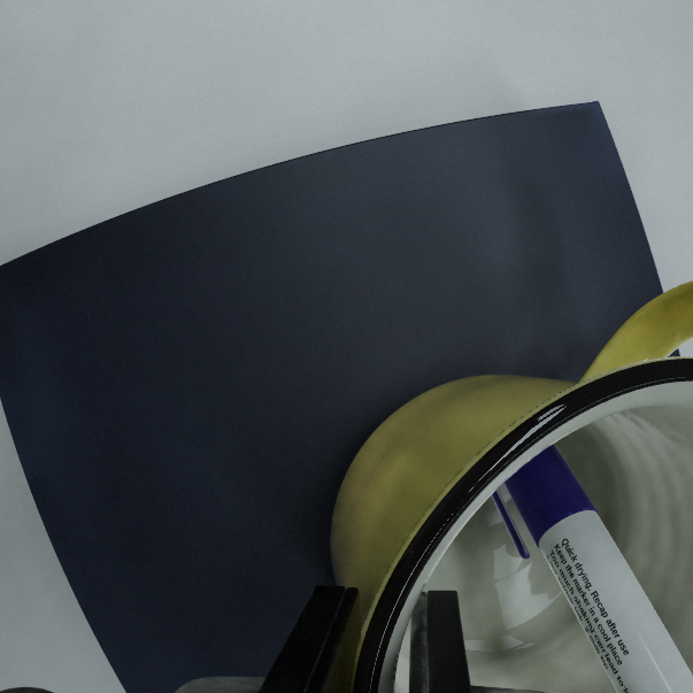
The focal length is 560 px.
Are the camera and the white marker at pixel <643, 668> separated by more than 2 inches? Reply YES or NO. YES
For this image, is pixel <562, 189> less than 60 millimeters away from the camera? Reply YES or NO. NO
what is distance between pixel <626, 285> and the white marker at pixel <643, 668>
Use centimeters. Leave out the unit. 11.9
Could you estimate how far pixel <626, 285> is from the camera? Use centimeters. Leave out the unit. 16.2
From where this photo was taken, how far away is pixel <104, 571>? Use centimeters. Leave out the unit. 14.5
